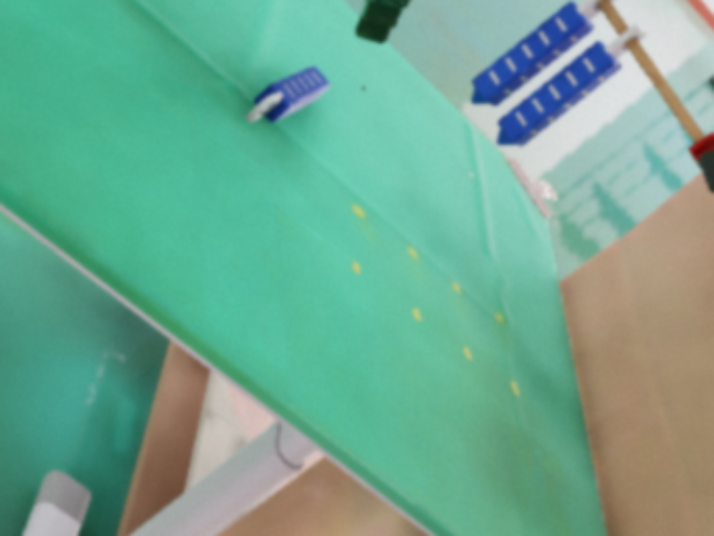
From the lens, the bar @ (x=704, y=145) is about 75.2 centimeters away.
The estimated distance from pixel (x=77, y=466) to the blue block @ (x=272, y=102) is 82.9 centimeters.
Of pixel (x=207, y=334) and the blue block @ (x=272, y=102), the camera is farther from the blue block @ (x=272, y=102).
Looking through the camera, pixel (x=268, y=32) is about 91.7 centimeters away.
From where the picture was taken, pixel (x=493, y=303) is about 92.5 centimeters away.
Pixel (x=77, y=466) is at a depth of 147.6 centimeters.
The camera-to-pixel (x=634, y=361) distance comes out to 93.2 centimeters.
